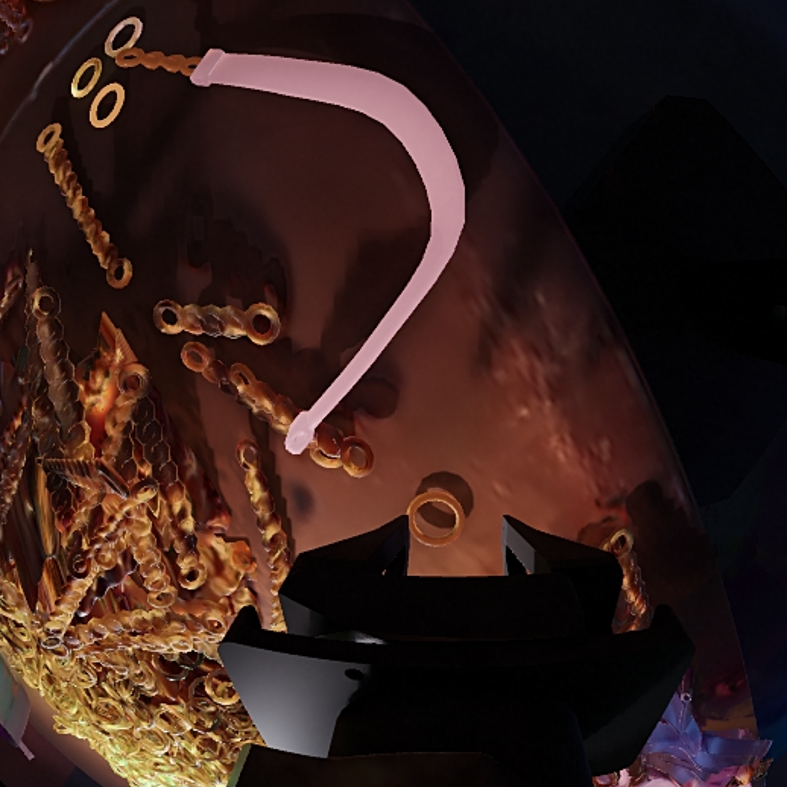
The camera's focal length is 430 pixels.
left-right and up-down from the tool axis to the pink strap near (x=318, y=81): 6 cm left and 19 cm up
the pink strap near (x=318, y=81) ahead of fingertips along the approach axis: 2 cm
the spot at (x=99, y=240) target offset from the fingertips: 19 cm left, 13 cm up and 2 cm forward
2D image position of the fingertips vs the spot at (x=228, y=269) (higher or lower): lower
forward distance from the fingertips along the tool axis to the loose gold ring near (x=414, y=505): 2 cm
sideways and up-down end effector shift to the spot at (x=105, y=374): 18 cm left and 6 cm up
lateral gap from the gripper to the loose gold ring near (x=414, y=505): 2 cm left
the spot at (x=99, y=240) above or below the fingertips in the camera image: above
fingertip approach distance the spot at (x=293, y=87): 2 cm
